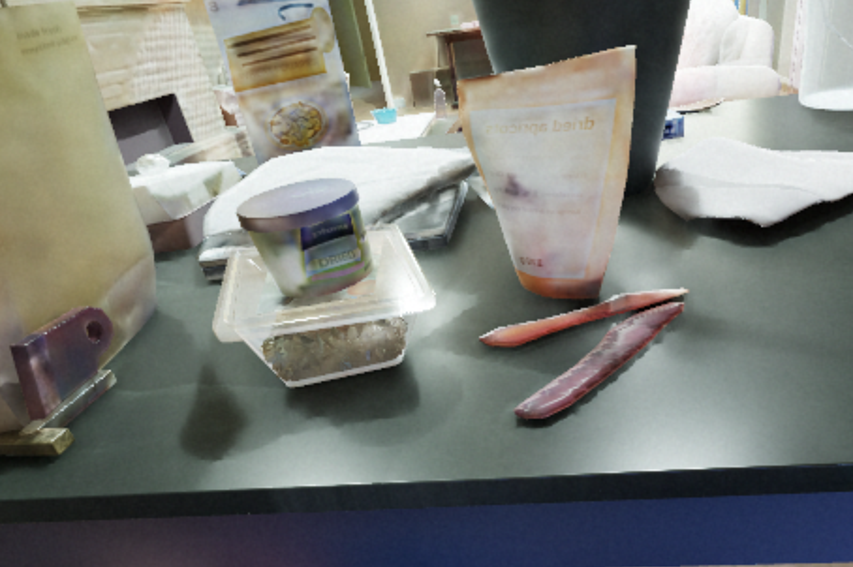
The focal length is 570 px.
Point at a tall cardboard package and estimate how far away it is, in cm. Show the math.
Position in the image: (284, 70)
Edges: (227, 71), (338, 46)
Apparent size = √((338 − 227)² + (71 − 46)²) = 114 px
Real size ≈ 18.4 cm
Depth = focal length × real size / apparent size = 570 × 18.4 / 114 = 92.0 cm
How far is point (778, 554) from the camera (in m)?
0.371
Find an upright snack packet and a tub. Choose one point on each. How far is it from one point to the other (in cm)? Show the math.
Upright snack packet: at (545, 168), depth ≈ 45.4 cm
Tub: at (301, 250), depth ≈ 39.6 cm
Offset across the image ≈ 18.9 cm
Depth offset = 45.4 − 39.6 = 5.8 cm
Total distance = √(offset across the image² + depth offset²) = √(18.9² + 5.8²) = 19.8 cm
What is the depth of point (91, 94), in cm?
46.6
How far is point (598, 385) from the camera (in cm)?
38.6
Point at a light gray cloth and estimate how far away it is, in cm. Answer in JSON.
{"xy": [692, 184], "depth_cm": 65.6}
